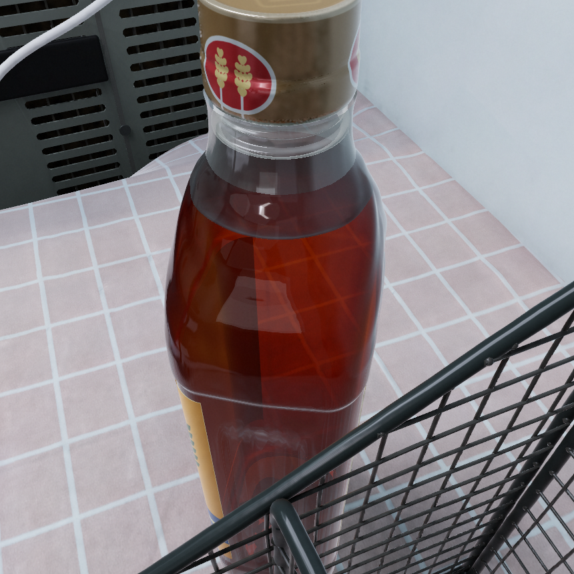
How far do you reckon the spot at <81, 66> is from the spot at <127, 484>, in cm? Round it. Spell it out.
Forty-two centimetres
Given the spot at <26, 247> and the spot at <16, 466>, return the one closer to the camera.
The spot at <16, 466>
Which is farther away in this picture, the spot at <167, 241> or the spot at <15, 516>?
The spot at <167, 241>
